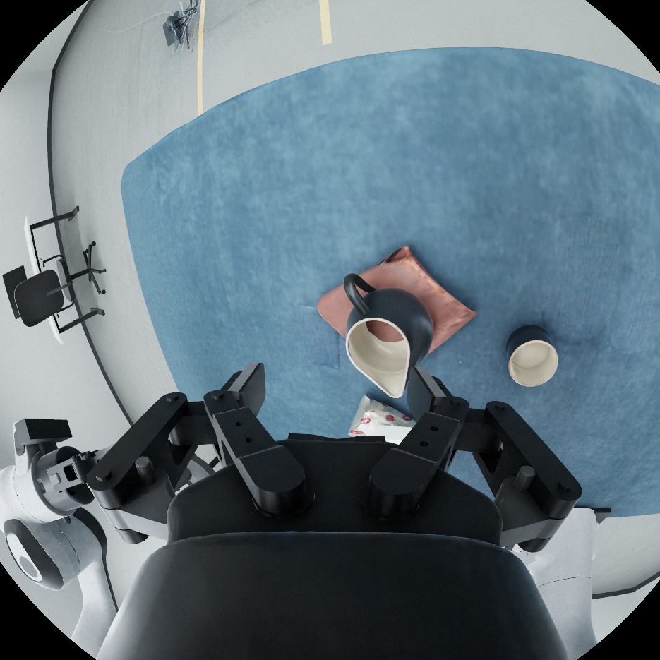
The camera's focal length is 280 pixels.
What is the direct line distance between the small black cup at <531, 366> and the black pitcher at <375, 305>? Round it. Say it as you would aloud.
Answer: Twenty centimetres.
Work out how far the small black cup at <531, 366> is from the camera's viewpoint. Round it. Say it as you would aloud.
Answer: Twenty-seven centimetres.
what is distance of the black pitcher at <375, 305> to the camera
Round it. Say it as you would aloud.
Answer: Twenty-five centimetres.
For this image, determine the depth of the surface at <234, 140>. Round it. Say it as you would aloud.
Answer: Thirty-two centimetres.
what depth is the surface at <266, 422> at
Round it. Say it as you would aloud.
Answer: Fifty-seven centimetres.
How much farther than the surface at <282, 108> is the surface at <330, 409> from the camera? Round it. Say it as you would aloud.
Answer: Nineteen centimetres.
